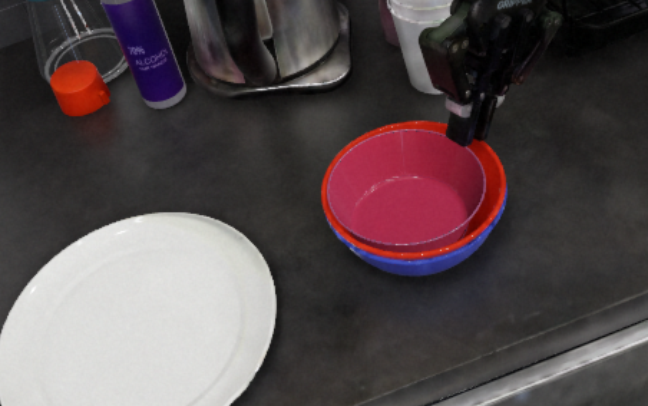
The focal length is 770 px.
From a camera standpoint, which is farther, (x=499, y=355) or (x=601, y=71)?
(x=601, y=71)

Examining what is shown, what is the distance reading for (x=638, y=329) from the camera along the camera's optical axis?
59.6 cm

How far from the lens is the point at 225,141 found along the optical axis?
741 millimetres

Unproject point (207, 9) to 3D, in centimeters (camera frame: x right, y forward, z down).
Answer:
(-10.9, 71.1, -18.0)

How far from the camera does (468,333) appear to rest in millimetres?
565

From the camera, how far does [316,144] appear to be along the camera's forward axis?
0.72 meters

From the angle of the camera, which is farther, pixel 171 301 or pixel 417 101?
pixel 417 101

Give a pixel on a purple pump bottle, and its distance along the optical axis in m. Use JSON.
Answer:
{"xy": [126, 16], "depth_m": 0.699}

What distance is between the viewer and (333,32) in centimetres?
77.1

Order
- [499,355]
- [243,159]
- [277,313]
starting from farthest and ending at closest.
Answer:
[243,159]
[277,313]
[499,355]

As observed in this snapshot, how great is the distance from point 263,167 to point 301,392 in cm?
23.2

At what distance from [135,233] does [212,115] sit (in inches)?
6.37

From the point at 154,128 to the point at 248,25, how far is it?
198 mm

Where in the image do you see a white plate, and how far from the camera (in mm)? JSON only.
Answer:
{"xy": [89, 323], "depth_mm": 616}

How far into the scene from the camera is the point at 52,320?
2.047ft

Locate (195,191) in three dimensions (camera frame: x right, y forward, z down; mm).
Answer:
(-118, 703, -11)

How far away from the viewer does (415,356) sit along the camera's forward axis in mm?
560

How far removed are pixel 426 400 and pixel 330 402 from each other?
0.08 m

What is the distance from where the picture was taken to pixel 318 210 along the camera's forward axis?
66.5cm
